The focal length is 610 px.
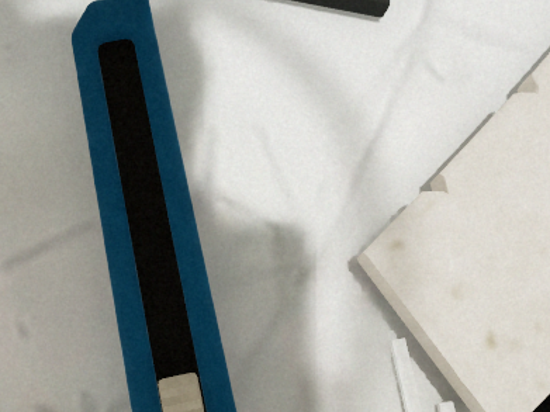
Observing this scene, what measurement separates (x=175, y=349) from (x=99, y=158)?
45 millimetres

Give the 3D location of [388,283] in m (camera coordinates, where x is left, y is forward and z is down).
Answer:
(-0.025, 0.137, 0.017)

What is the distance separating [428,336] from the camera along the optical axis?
0.442 ft

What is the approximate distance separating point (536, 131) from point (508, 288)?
3.8 cm

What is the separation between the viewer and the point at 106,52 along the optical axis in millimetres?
144

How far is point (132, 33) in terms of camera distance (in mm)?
143

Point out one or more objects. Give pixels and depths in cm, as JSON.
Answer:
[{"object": "blue utility knife", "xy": [137, 166], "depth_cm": 13.8}]

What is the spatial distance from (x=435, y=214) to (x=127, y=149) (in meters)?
0.071

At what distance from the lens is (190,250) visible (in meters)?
0.130

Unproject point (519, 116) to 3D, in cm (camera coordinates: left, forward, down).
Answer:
(-5.6, 15.0, -2.1)

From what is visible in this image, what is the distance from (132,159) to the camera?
0.453 ft

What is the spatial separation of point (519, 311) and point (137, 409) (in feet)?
0.274

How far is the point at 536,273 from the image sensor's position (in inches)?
5.51

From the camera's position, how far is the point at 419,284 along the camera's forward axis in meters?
0.137

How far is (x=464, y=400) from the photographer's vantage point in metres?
0.138
